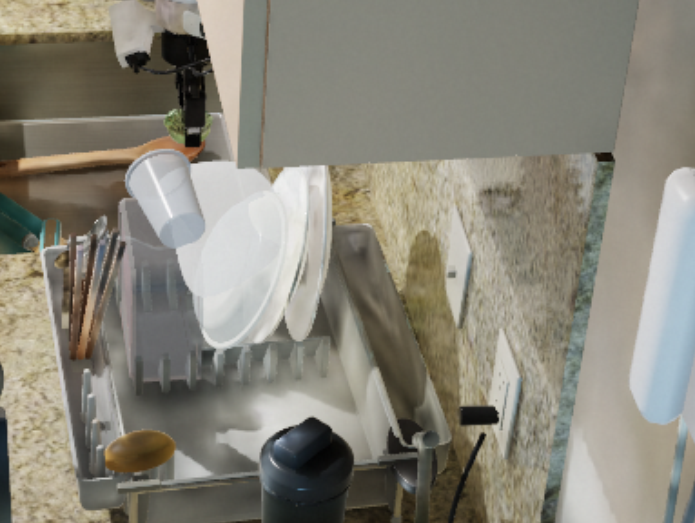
dist the teal utensil seen at (39, 229) to the spot at pixel (683, 68)?
A: 2.79 meters B: 5.47 meters C: 1.42 meters
C
Camera-wise, the black bottle seen at (294, 476) or the teal utensil seen at (39, 229), which is closer?
A: the teal utensil B: the black bottle
B
Is the spot at pixel (60, 4) less than 1.2 meters out from the lens?
A: No B: Yes
A
Find the depth of the spot at pixel (285, 362).
A: 9.02 meters B: 2.37 meters C: 1.22 meters D: 4.63 meters
B
